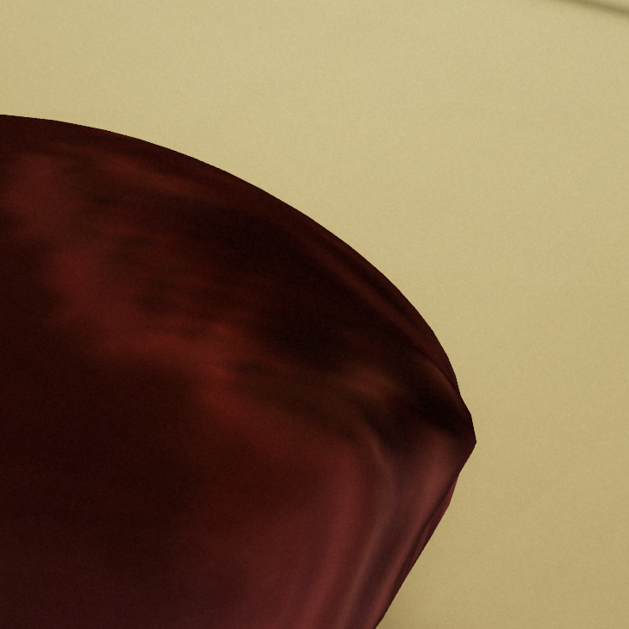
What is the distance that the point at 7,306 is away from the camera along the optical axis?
270 mm

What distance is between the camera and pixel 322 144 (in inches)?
17.02

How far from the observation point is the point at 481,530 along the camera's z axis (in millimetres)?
351

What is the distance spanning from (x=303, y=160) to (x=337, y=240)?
0.122 m

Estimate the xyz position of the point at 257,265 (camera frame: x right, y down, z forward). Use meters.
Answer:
(-0.005, -0.004, 0.282)

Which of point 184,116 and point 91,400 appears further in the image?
point 184,116

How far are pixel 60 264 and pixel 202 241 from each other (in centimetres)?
1.4

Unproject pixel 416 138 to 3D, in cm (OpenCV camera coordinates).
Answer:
(1.3, -2.2, 43.5)

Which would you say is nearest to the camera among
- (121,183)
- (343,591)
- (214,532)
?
(214,532)

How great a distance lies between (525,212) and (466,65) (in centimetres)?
4.4

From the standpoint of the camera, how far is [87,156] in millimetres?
299

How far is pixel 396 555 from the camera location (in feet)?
0.917

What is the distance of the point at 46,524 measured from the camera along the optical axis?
0.254 metres

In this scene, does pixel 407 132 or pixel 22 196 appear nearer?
pixel 22 196

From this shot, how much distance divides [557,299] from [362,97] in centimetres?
5.8

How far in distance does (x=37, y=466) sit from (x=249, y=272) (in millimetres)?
31

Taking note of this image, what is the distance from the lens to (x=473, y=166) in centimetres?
42.9

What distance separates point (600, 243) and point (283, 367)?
0.494 ft

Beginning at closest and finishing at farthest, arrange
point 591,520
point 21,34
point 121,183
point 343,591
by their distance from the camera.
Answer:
1. point 343,591
2. point 121,183
3. point 591,520
4. point 21,34

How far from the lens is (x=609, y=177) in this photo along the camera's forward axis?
1.404ft

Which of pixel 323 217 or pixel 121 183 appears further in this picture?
pixel 323 217

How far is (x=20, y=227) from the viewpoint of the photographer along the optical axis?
0.921 feet

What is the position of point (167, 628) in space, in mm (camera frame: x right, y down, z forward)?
(-10, 22, 251)
